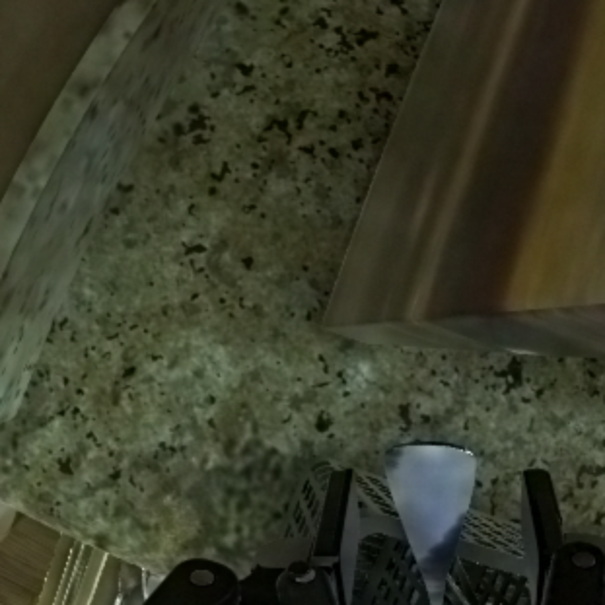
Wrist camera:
### I'd like the distance from the camera to the spot at [594, 209].
A) 5.1in
B) 3.2in
B

### What's the straight distance from the spot at [493, 150] over to the silver spoon @ [419, 493]?
A) 8.3in
B) 3.9in
B

### Given 4in, is the spot at [493, 150] nearer the camera than that?
A) No
B) Yes
A

### Does the gap between the lens and the silver spoon @ [419, 493] exceed 3.2in?
A) Yes
B) No
A

### From the camera's point of view, is the spot at [314, 547] more than 2.6in away?
A) Yes
B) No
A

### how far apart the spot at [107, 195] and the spot at [37, 500]
A) 6.7in
B) 3.6in
A

### What depth would a depth sensor at the camera report for the spot at [234, 463]?
A) 13.6in
B) 28.6in
C) 6.4in
A

